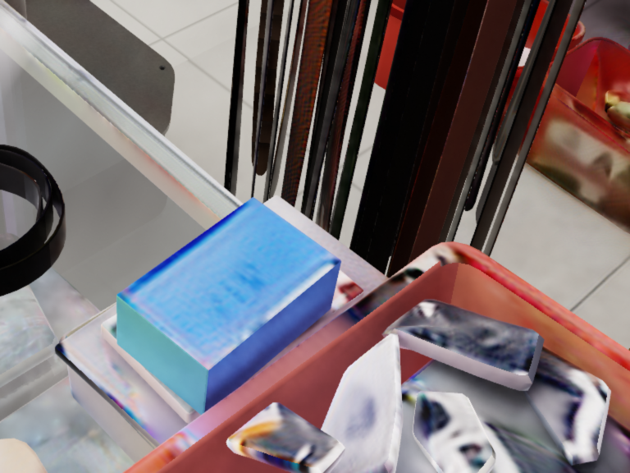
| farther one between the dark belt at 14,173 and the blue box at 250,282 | The dark belt. |
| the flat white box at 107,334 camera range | 797 mm. |
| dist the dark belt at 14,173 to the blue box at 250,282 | 327 mm. |
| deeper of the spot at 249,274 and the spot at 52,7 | The spot at 52,7. |
